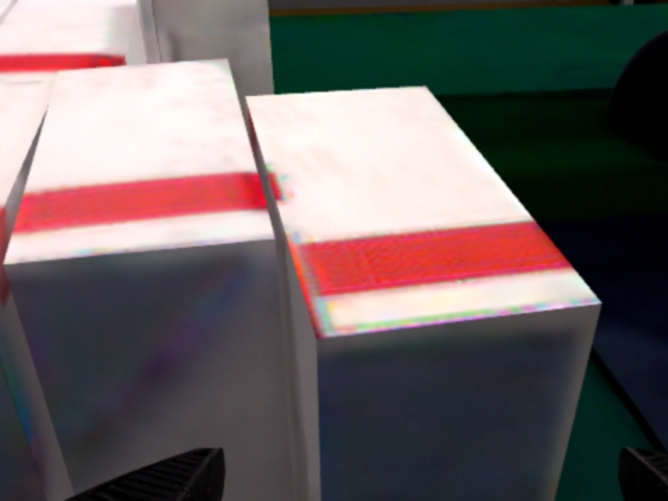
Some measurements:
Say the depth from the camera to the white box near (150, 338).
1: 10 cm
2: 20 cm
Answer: 2
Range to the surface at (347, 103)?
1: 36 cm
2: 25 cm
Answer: 2
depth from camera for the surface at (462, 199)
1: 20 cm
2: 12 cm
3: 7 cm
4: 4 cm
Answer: 1
